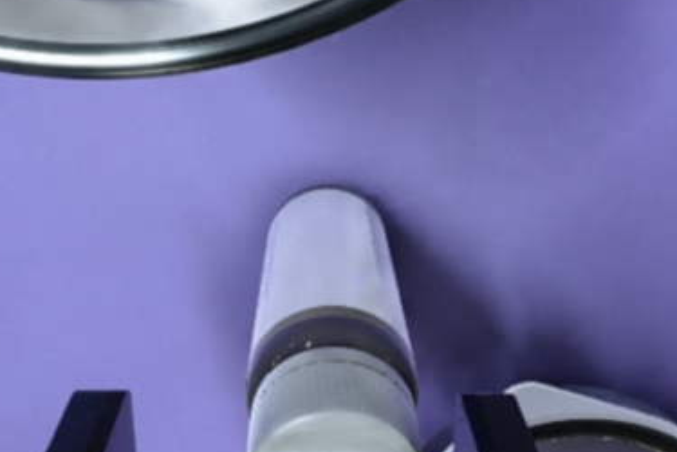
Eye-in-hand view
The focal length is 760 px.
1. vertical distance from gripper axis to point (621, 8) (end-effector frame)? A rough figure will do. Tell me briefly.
Looks like 5 cm up.
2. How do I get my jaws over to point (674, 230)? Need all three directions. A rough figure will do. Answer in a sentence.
Travel 8 cm to the right, 1 cm up and 6 cm forward.
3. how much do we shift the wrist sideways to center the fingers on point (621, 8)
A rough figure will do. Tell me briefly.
Probably 6 cm to the right.
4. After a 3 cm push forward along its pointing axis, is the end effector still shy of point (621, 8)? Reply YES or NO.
YES.
